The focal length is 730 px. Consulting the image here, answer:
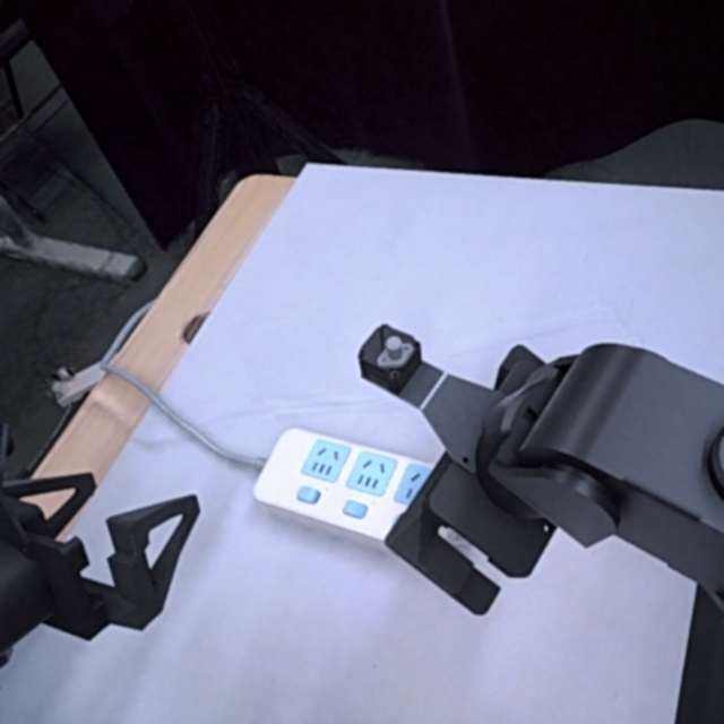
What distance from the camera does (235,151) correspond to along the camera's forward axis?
180.4cm

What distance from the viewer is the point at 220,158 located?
173.6cm

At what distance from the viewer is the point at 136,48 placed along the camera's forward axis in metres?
1.684

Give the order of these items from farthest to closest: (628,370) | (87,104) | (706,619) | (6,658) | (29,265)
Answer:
(29,265) > (87,104) > (706,619) > (6,658) > (628,370)

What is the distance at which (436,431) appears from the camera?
379mm

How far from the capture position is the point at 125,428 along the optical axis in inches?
28.91

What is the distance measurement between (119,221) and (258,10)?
694 millimetres

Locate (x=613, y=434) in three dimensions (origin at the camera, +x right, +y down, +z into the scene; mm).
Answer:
(97, 28, 283)

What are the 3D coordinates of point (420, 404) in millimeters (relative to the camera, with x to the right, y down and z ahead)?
(30, 22, 380)

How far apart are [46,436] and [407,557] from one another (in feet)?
4.689

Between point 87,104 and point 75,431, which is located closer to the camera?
point 75,431

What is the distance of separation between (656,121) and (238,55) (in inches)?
39.62

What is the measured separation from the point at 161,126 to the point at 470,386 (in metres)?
1.606

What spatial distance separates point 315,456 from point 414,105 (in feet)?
4.275

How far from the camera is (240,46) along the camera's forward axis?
1.777 m

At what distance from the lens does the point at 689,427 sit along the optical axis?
0.921 feet

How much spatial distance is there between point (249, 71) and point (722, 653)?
5.404 feet

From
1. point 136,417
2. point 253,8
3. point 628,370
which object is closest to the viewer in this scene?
point 628,370

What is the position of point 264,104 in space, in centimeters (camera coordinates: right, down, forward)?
(-22.7, -59.7, 170.2)

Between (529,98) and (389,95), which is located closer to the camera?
(529,98)

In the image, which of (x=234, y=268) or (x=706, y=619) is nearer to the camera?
(x=706, y=619)

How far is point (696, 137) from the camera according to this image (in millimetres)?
1671

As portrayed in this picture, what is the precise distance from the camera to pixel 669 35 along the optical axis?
1.527m
